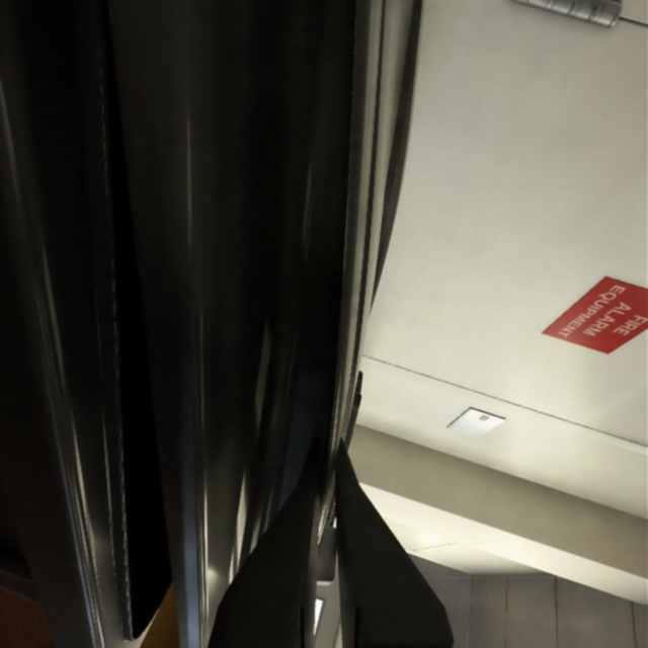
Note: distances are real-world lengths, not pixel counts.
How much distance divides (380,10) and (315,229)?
56mm

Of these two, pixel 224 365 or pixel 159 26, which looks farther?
pixel 224 365

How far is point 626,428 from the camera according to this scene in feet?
3.80

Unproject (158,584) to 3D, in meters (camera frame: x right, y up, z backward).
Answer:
(-0.131, -0.206, -0.326)

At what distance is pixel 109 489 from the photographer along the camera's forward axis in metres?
0.17

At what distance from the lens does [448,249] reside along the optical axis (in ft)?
2.67

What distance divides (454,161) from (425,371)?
0.69 metres

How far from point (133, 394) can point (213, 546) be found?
28.1cm

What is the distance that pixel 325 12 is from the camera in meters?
0.10

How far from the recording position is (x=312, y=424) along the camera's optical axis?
0.17m

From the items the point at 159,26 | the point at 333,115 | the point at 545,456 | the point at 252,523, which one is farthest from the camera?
the point at 545,456

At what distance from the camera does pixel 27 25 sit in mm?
73

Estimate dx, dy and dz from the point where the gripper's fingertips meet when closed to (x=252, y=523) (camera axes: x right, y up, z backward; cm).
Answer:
(-3.9, -5.3, -4.5)

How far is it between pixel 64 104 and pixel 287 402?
12.0 centimetres

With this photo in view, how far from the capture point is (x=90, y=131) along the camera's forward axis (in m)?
0.09

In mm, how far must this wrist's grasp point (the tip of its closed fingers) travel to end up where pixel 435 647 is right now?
82

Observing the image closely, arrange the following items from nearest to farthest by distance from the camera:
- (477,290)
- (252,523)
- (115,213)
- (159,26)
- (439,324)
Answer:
(159,26), (252,523), (115,213), (477,290), (439,324)

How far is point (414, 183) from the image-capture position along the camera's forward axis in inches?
28.15

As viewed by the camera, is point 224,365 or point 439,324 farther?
point 439,324

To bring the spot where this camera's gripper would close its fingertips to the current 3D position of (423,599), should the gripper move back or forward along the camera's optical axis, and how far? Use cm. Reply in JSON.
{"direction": "back", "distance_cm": 6.6}

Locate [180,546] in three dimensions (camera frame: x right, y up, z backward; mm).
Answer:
(-56, -86, -160)

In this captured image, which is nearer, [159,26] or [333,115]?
[159,26]

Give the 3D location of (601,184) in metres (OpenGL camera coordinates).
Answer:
(0.421, 0.211, -0.625)

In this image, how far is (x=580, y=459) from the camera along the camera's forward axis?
55.73 inches

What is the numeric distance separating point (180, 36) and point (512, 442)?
1.63m

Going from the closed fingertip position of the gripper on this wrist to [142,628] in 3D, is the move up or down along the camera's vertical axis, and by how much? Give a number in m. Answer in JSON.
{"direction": "down", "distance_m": 0.165}

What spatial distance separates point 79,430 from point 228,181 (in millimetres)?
97
